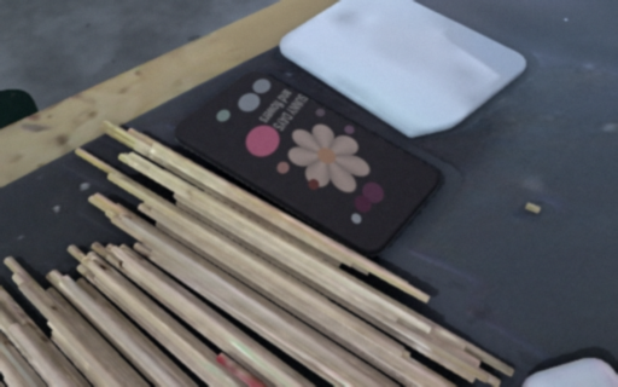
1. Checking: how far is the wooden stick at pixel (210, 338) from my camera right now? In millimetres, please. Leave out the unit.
237
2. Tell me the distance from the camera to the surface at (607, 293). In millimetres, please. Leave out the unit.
247
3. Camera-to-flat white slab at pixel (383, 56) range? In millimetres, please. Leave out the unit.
354
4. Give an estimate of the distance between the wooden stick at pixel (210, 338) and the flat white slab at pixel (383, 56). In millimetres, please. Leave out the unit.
246
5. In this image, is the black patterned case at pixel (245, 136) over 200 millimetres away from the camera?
yep
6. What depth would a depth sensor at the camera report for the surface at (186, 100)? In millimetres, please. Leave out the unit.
344
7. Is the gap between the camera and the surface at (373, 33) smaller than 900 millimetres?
yep
